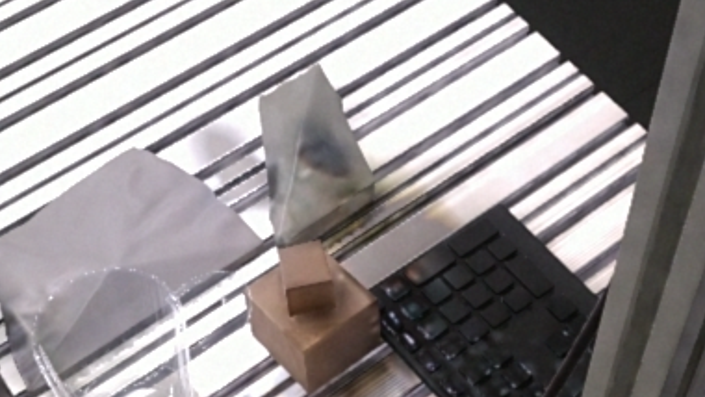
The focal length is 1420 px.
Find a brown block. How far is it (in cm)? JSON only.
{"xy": [299, 299], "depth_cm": 88.8}
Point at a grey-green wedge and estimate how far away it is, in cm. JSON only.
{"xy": [316, 132], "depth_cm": 101.3}
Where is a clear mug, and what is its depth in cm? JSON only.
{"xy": [125, 325], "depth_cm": 87.9}
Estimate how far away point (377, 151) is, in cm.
105.1
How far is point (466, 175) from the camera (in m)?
1.058
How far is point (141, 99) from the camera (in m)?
1.069
